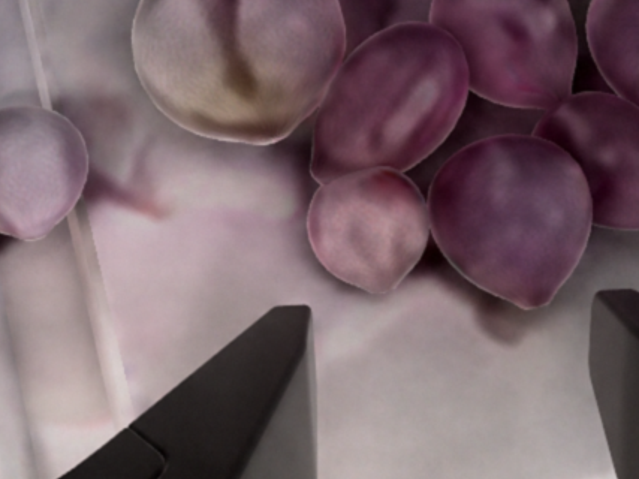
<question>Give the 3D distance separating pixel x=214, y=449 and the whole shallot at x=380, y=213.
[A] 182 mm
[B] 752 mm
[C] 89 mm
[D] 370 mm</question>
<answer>[C]</answer>
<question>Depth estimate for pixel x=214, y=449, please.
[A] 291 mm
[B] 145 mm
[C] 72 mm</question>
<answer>[C]</answer>
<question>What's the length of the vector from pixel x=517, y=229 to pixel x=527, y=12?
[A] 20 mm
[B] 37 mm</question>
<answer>[B]</answer>
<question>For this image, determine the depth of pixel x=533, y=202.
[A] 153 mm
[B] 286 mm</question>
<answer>[A]</answer>
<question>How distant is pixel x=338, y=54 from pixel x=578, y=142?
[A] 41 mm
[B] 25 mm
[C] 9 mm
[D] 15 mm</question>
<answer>[A]</answer>
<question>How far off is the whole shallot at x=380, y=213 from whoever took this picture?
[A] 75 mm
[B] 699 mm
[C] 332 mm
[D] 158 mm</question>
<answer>[D]</answer>
